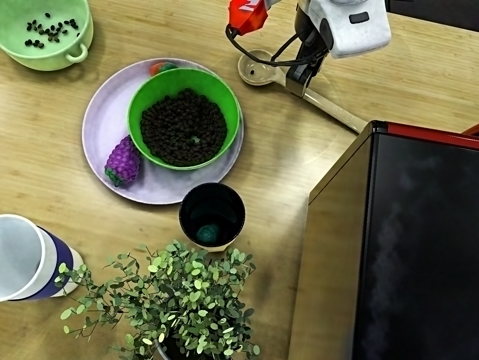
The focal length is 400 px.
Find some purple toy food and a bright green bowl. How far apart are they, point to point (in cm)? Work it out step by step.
Purple toy food: at (124, 156), depth ≈ 57.7 cm
Bright green bowl: at (174, 107), depth ≈ 62.5 cm
Offset in the image plane ≈ 10.1 cm
Depth offset = 62.5 - 57.7 = 4.8 cm
Total distance = √(offset in the image plane² + depth offset²) = √(10.1² + 4.8²) = 11.2 cm
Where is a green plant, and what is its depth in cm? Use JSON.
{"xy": [195, 334], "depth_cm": 36.5}
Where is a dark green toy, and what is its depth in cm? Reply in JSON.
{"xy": [217, 226], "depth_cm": 53.3}
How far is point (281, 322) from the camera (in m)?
0.555
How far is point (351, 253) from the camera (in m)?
0.330
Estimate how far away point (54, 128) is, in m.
0.631
